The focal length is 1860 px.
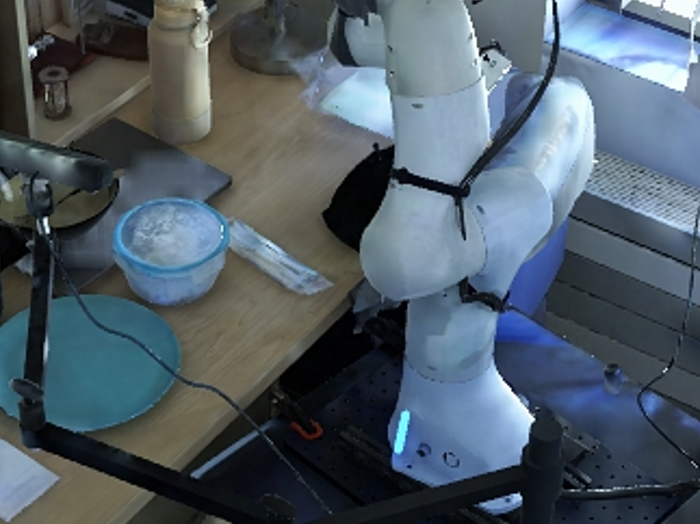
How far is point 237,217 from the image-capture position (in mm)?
2789

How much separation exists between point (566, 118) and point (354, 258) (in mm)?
378

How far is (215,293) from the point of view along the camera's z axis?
2.654 meters

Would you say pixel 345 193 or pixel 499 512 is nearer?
pixel 499 512

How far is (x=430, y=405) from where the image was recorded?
231.4cm

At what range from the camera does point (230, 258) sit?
2714mm

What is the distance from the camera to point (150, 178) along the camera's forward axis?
2830 mm

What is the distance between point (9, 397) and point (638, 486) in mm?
829

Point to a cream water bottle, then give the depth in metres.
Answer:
[183,83], 2.855 metres

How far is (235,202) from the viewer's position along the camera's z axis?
281.7cm

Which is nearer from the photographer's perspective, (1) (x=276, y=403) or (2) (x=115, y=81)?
(1) (x=276, y=403)

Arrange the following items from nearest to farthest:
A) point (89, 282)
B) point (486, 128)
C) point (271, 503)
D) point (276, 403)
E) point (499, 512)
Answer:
1. point (271, 503)
2. point (486, 128)
3. point (499, 512)
4. point (276, 403)
5. point (89, 282)

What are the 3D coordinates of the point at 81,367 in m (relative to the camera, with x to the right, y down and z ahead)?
(-0.364, 0.142, 2.525)

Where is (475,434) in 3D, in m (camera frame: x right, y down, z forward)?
(0.155, 0.212, 2.302)

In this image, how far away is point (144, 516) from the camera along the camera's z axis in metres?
2.431

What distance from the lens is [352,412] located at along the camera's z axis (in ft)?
8.123

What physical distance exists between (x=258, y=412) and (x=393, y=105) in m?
0.640

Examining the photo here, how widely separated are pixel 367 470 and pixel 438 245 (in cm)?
39.7
